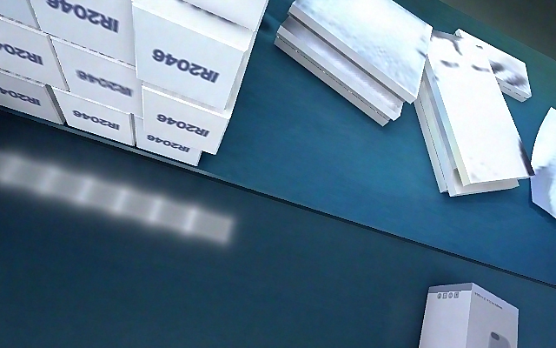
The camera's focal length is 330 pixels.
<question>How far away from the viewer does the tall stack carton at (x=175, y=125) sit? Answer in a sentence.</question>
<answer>The tall stack carton at (x=175, y=125) has a depth from the camera of 7.6 inches.</answer>
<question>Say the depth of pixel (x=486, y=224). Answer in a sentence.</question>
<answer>Looking through the camera, pixel (x=486, y=224) is about 13.6 inches away.</answer>
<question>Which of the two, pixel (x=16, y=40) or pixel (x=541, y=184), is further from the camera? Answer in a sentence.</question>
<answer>Between pixel (x=16, y=40) and pixel (x=541, y=184), the object deeper in the scene is pixel (x=541, y=184).</answer>
